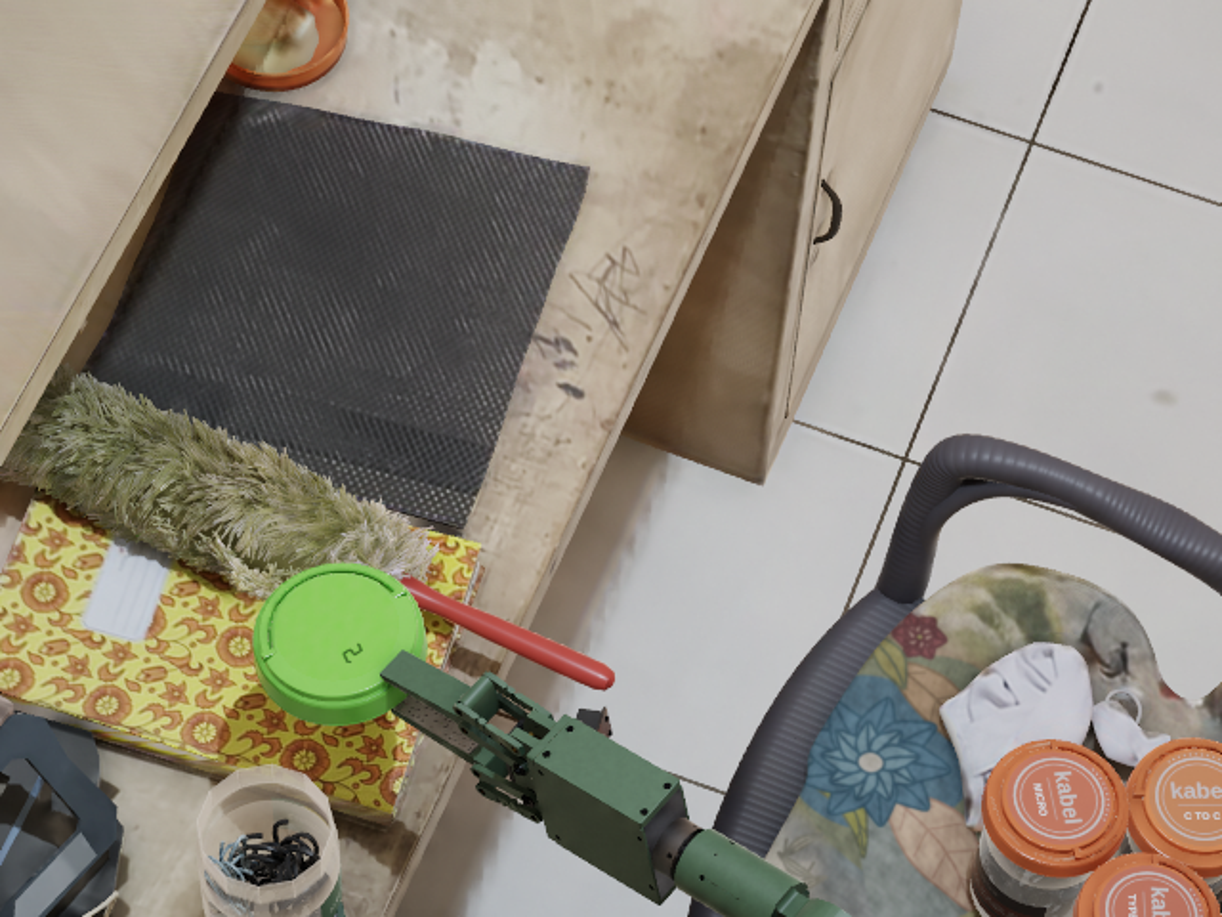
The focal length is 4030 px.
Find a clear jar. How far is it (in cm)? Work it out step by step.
Position in the image: (262, 849)
Edge pixels: (197, 840), (337, 840)
Apparent size = 337 - 197 = 140 px
Physical size ≈ 9.1 cm
Depth = focal length · physical size / apparent size = 4030 · 9.1 / 140 = 261.9 cm
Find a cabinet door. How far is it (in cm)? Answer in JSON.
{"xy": [877, 56], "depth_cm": 359.1}
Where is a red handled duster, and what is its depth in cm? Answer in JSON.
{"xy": [189, 509], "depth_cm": 279.0}
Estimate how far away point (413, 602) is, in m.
2.645
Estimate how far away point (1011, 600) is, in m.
3.209
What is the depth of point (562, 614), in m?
3.792
